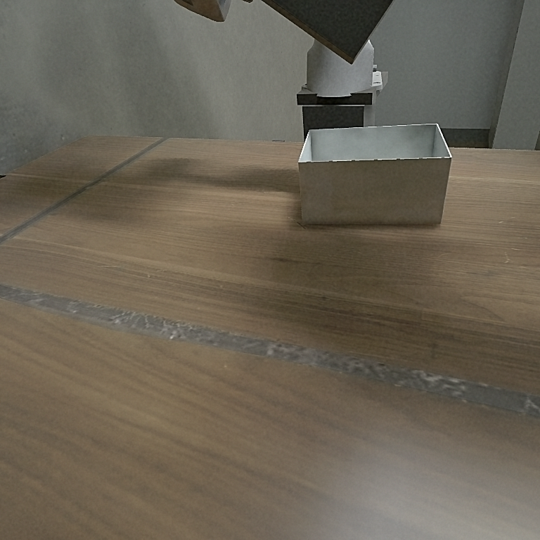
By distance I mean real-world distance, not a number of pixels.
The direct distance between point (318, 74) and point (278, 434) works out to 82 cm.
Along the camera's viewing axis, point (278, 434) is 27 cm out.
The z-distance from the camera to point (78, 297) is 42 cm.
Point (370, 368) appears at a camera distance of 30 cm.
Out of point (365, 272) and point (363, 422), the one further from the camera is point (365, 272).
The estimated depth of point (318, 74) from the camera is 89 cm.
